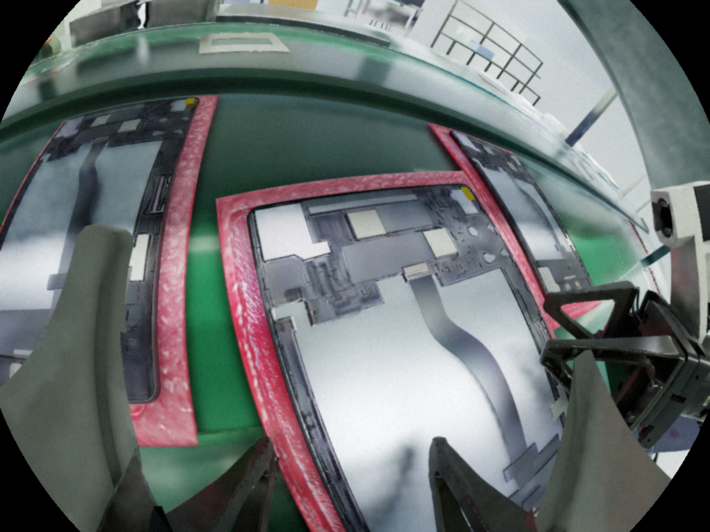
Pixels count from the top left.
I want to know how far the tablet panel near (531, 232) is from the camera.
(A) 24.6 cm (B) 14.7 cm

(A) 24.6 cm

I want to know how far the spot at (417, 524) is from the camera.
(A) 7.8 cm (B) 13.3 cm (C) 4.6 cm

(A) 7.8 cm

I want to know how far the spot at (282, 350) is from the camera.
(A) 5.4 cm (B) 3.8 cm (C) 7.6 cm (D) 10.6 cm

(D) 10.6 cm

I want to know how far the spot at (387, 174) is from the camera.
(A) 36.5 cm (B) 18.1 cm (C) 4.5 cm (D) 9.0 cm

(B) 18.1 cm

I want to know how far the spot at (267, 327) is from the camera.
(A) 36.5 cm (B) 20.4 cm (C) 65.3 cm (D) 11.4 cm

(D) 11.4 cm

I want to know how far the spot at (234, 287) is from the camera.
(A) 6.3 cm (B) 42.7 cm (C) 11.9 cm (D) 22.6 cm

(C) 11.9 cm

